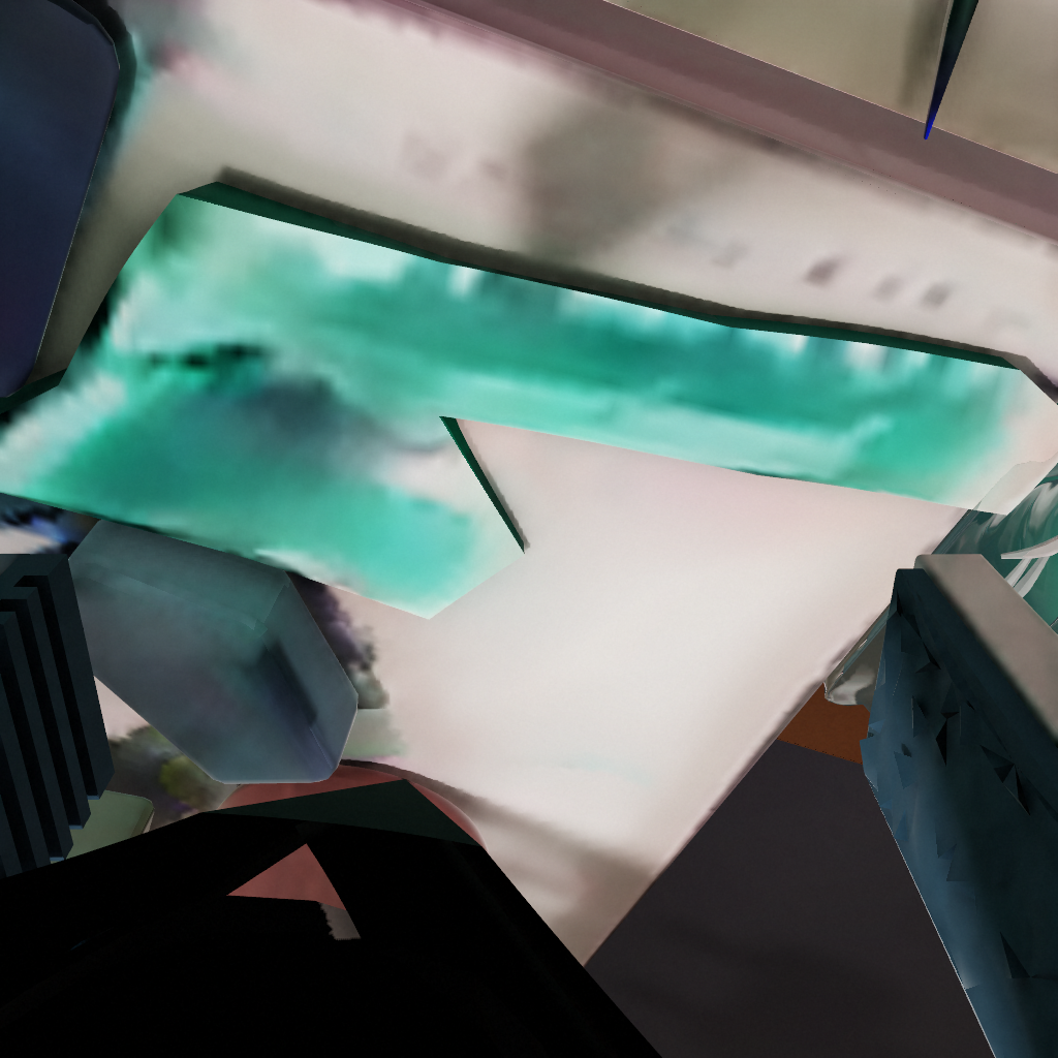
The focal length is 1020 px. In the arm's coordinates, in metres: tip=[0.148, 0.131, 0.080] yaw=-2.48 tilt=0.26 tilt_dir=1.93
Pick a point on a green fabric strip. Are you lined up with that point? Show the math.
Green fabric strip: at (325, 393)
Spot straight below the gripper: (548, 225)
Offset right in the picture: about -0.040 m
Offset up in the picture: about -0.030 m
Picture right, in the arm's axes = (cos(yaw), sin(yaw)) = (cos(-2.48), sin(-2.48)) = (-0.789, -0.614)
Picture up, in the arm's axes = (-sin(yaw), cos(yaw)) = (0.614, -0.789)
Move = offset right * picture right + offset up * picture up = -0.040 * (-0.789, -0.614) + (-0.030) * (0.614, -0.789) = (0.013, 0.048) m
Goal = tip + move = (0.148, 0.131) + (0.013, 0.048) = (0.161, 0.179) m
Distance to move = sqrt(0.013^2 + 0.048^2) = 0.050 m
Lined up (within 0.02 m)? 0.050 >= 0.02, so no
